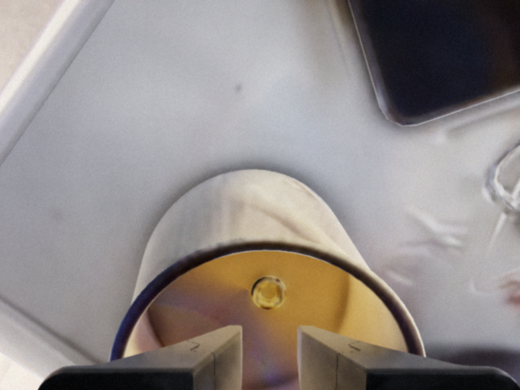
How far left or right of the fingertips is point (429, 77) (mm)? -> Looks like 54 mm to the right.
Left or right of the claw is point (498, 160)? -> From what I can see, right.
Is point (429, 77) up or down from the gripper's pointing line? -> For pointing at point (429, 77), the required vertical shift in the tool frame is up.
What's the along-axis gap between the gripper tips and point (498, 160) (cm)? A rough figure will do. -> Around 5 cm forward.
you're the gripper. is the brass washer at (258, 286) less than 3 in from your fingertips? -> Yes.
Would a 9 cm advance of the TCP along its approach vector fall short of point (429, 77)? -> No.
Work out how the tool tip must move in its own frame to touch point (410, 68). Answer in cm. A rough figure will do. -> Move the gripper 5 cm to the right, 8 cm up and 5 cm forward.
